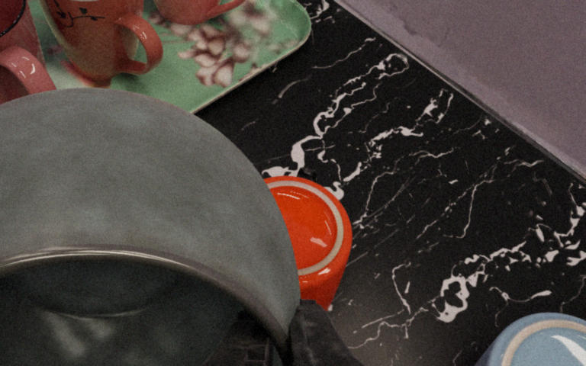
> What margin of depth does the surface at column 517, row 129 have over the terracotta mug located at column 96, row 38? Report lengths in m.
0.121
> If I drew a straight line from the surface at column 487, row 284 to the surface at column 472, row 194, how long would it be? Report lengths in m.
0.084
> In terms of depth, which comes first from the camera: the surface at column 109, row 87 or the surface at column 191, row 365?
surface at column 191, row 365
